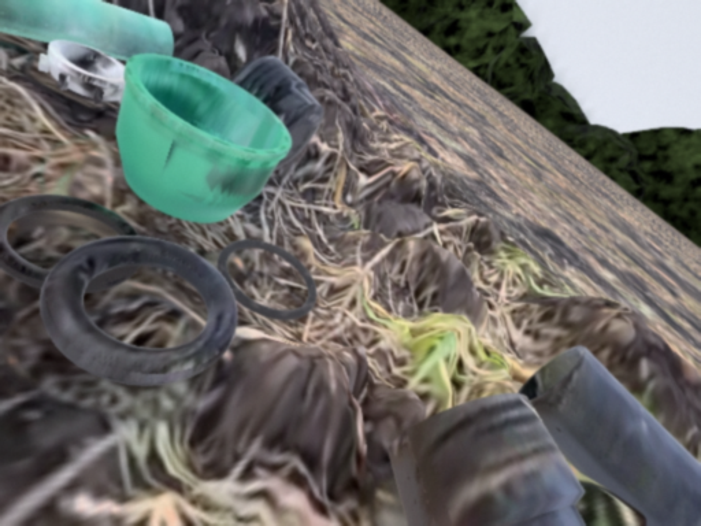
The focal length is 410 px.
Give an estimate of the distance between the green nut @ 201,148 and the dark seal ring @ 156,369.
=> 80 mm
the depth at the dark seal ring @ 156,369?
=> 106 mm
how far away is the green nut @ 201,148 from the camera in this shot
=> 147 mm
What's the range from the camera to the spot at pixel 126,349?
=> 104 mm
Could you estimate how far the white grip ring @ 111,80 is from the camera?
=> 195 mm
The white grip ring @ 111,80 and the spot at pixel 214,141: distance?
=> 95 mm
